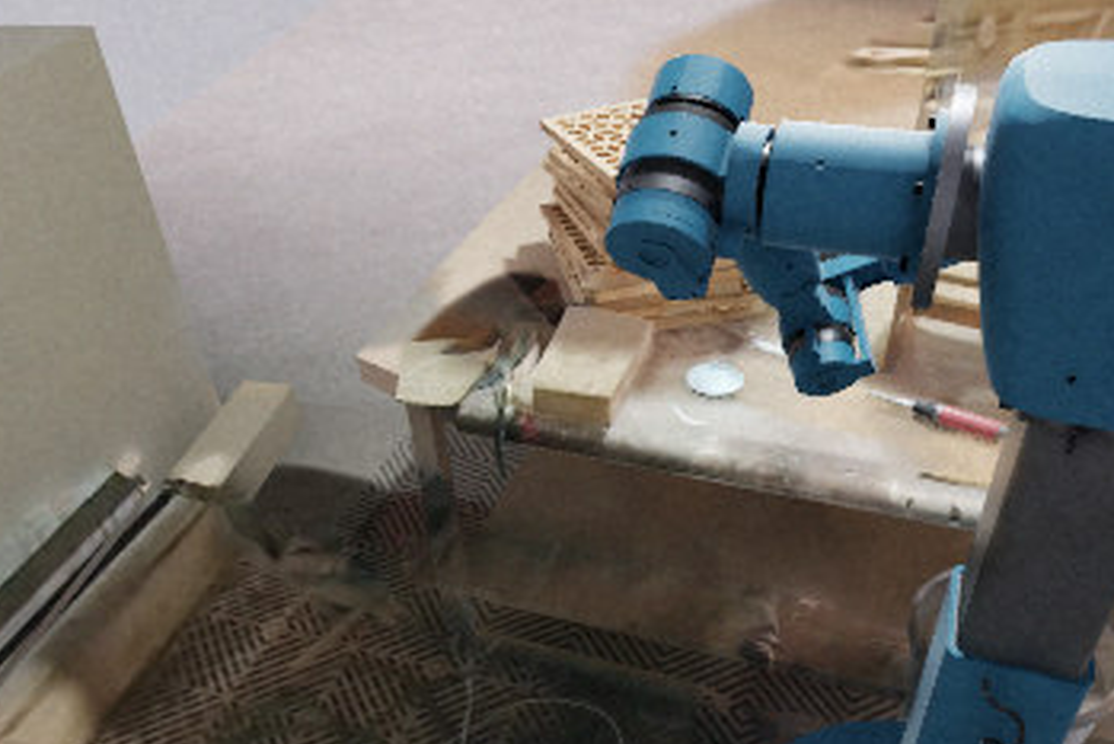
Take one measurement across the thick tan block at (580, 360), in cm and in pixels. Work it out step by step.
Actual size ≈ 14.6 cm
Opposite edges: (549, 344), (632, 386)
Size in pixels = √((632 - 549)² + (386 - 344)²) = 93 px
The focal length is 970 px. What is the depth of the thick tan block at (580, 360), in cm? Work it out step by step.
Distance from the camera = focal length × actual size / size in pixels = 970 × 14.6 / 93 = 152.3 cm
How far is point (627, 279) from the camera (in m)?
1.599
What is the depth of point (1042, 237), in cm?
69.4
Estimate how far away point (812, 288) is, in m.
1.064
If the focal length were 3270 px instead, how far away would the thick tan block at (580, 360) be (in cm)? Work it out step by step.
Distance from the camera = focal length × actual size / size in pixels = 3270 × 14.6 / 93 = 513.4 cm
